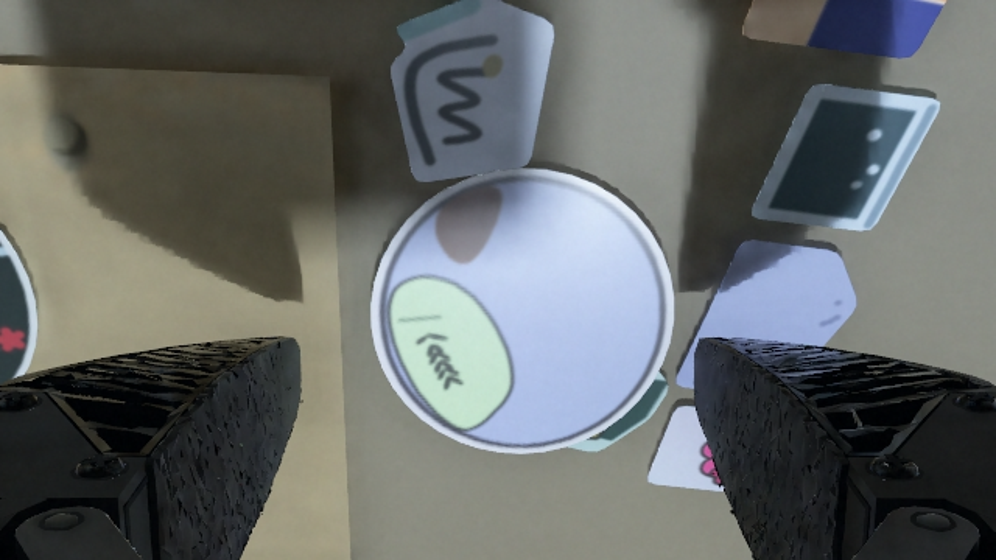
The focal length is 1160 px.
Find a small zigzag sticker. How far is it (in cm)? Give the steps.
Pixel: (459, 105)
Edges: (394, 91), (544, 91)
Apparent span = 544 - 394 = 150 px
Real span ~ 2.3 cm
Distance = focal length * real span / apparent span = 1160 * 2.3 / 150 = 17.8 cm
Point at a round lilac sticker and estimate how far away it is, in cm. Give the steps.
Pixel: (528, 364)
Edges: (370, 311), (673, 311)
Apparent span = 673 - 370 = 303 px
Real span ~ 5.3 cm
Distance = focal length * real span / apparent span = 1160 * 5.3 / 303 = 20.3 cm
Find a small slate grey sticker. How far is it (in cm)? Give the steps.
Pixel: (858, 153)
Edges: (814, 225), (878, 90)
Apparent span = sqrt((878 - 814)**2 + (225 - 90)**2) = 149 px
Real span ~ 2.5 cm
Distance = focal length * real span / apparent span = 1160 * 2.5 / 149 = 19.5 cm
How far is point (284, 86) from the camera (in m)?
0.178
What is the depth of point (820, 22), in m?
0.172
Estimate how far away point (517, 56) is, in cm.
17.5
